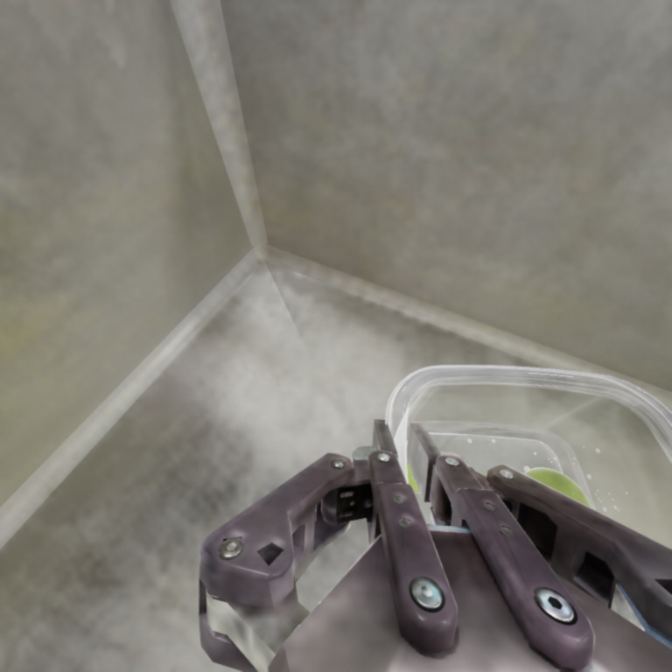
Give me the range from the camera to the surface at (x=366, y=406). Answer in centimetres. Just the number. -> 23.4
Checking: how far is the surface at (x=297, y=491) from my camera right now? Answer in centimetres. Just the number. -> 9.2
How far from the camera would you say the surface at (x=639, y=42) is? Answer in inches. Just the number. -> 4.6
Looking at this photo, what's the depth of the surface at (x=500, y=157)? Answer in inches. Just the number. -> 6.4
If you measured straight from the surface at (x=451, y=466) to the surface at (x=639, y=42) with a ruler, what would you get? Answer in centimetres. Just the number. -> 18.6
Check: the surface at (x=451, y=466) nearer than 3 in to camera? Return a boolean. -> False
